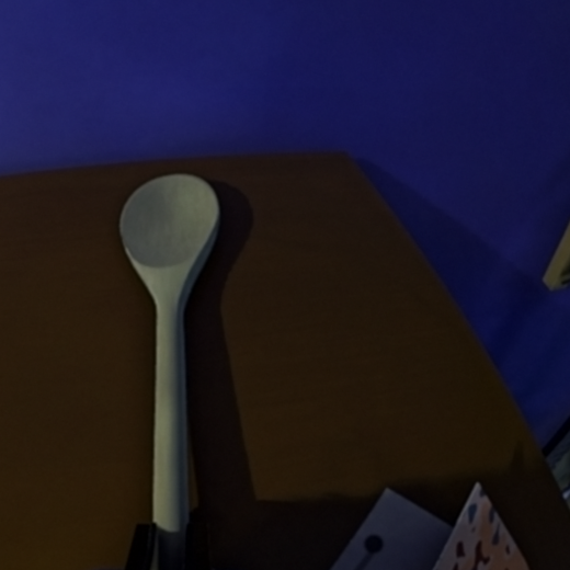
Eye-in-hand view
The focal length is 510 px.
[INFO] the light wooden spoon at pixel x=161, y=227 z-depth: 27 centimetres
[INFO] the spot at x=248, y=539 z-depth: 16 centimetres
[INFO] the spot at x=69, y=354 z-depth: 20 centimetres
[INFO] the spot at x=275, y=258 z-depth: 27 centimetres
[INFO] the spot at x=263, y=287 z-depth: 25 centimetres
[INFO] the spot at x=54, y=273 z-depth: 24 centimetres
